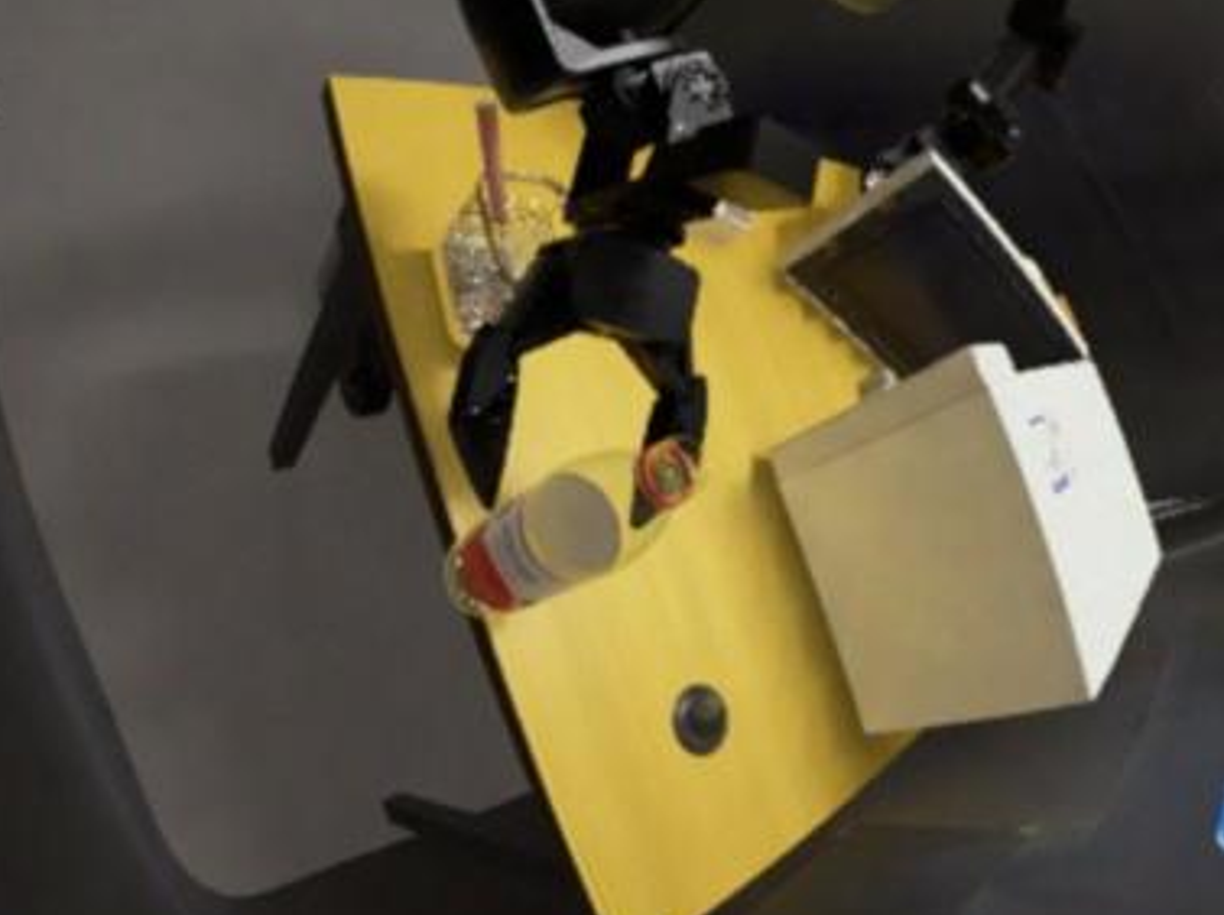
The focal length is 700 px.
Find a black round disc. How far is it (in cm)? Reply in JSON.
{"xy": [706, 708], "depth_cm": 55.3}
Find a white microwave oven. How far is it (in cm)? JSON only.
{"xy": [1037, 517], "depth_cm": 46.1}
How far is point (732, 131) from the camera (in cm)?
26.7
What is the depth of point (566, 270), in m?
0.345
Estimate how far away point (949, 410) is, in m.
0.506
